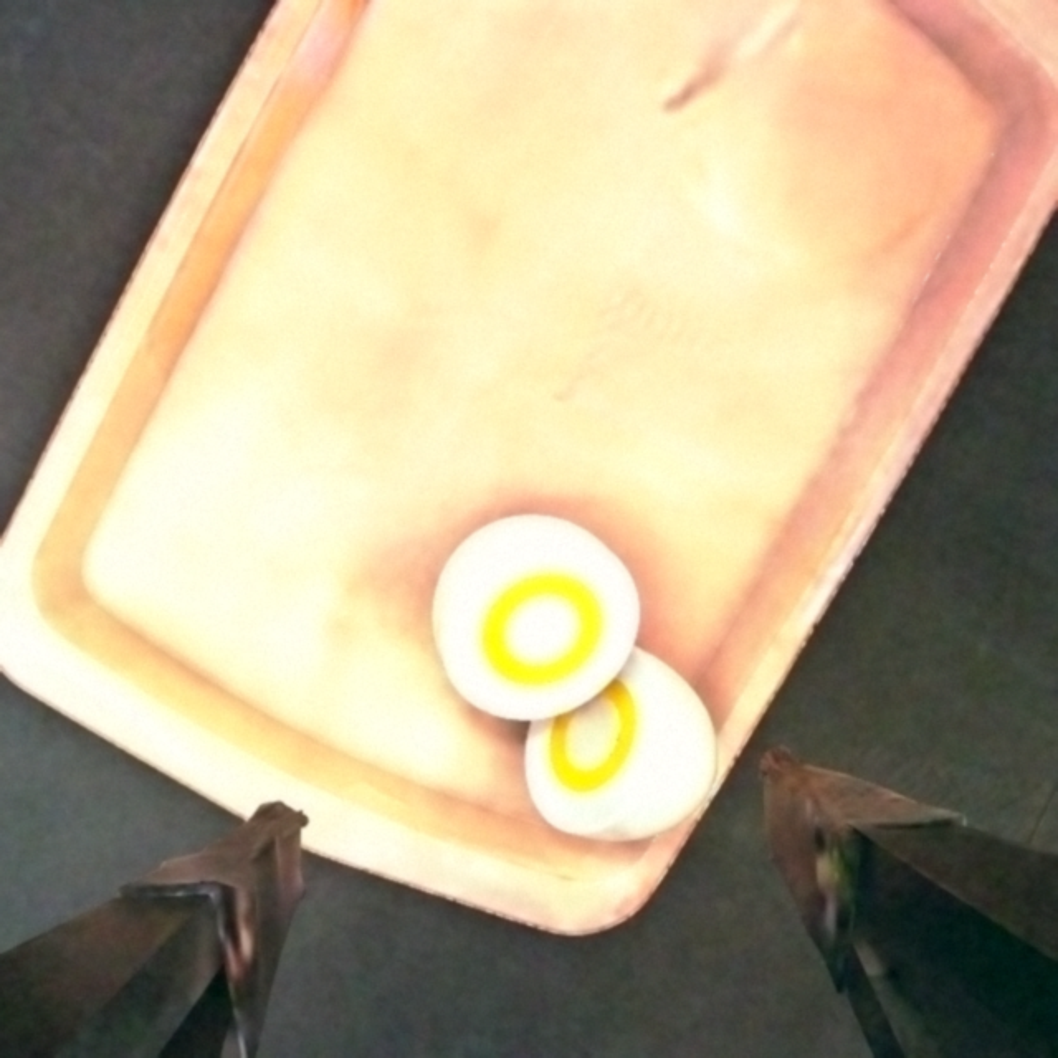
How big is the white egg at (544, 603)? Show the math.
Actual span ≈ 3.9 cm
Endpoints: (457, 691), (604, 544)
Span in pixels = √((604 - 457)² + (691 - 544)²) = 208 px
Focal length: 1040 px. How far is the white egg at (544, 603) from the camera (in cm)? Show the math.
Distance = focal length · actual span / span in pixels = 1040 · 3.9 / 208 = 19.5 cm
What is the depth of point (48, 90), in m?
0.195
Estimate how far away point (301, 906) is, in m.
0.226
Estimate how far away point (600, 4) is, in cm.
20.4
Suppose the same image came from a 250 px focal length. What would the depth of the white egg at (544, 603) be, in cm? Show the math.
Distance = focal length · actual span / span in pixels = 250 · 3.9 / 208 = 4.7 cm
